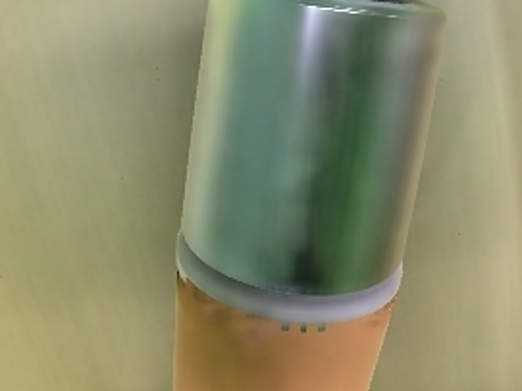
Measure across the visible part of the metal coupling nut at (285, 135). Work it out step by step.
Actual size ≈ 2.1 cm
Endpoints: (192, 121), (423, 157)
Size in the image = √((423 − 192)² + (157 − 121)²) = 234 px
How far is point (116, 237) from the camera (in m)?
0.108
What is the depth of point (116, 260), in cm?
11.0
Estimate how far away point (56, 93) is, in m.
0.098
